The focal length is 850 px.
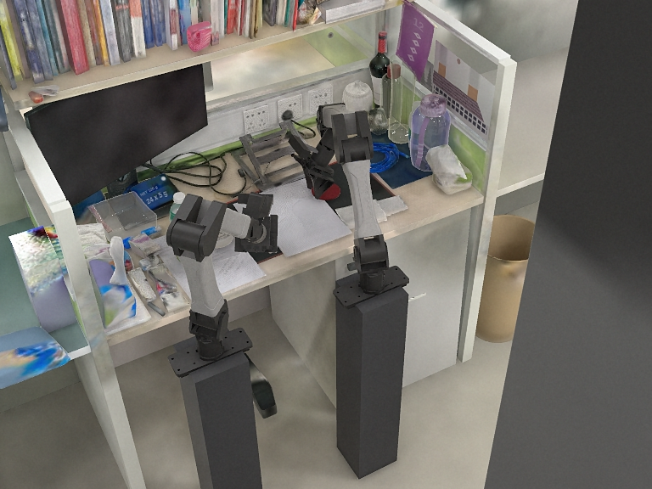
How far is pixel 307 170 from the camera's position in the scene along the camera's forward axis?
94.87 inches

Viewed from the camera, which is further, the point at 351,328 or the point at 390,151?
the point at 390,151

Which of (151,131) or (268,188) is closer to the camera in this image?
(151,131)

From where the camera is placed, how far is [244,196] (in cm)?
218.2

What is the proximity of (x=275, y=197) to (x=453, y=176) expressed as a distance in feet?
1.738

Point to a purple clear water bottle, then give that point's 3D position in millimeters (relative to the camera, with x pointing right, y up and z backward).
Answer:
[429, 135], at (304, 322, -2510)

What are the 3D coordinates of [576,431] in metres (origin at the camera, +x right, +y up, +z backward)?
(0.386, -0.288, -1.309)

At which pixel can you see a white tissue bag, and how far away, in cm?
[458,175], 245.1 cm

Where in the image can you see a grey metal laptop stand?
(270, 157)

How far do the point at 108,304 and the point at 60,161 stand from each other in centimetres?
39.7

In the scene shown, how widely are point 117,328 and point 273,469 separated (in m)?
0.832

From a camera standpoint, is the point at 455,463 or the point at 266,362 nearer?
the point at 455,463

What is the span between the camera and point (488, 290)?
2908 millimetres

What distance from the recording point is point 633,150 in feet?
3.291

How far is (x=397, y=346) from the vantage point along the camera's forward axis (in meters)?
2.332

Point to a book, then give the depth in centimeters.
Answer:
(45,61), 203.7 centimeters

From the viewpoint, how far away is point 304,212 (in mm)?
2468

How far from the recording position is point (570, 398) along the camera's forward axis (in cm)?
129.3

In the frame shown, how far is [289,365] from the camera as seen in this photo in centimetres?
300.7

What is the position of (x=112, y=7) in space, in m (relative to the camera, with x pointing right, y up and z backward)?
(-0.517, 0.575, -2.062)

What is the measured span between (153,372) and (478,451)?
3.763 feet
